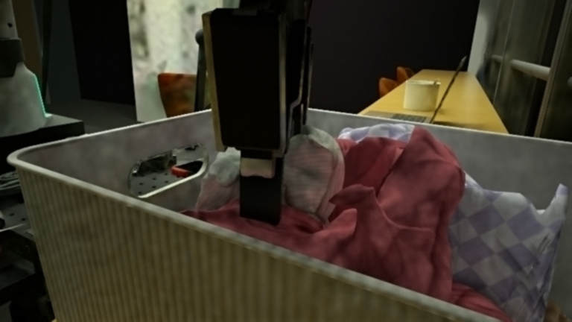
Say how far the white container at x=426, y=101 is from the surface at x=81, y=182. About 136.1 centimetres, straight-line.
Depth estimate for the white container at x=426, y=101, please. Looks like 138.7 centimetres.
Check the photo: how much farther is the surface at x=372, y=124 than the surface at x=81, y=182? Close to 20.3 centimetres.
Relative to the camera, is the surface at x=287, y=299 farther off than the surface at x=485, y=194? No.
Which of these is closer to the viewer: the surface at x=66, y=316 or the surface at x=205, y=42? The surface at x=205, y=42 is closer to the camera.
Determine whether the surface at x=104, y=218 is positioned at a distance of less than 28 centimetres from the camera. Yes.
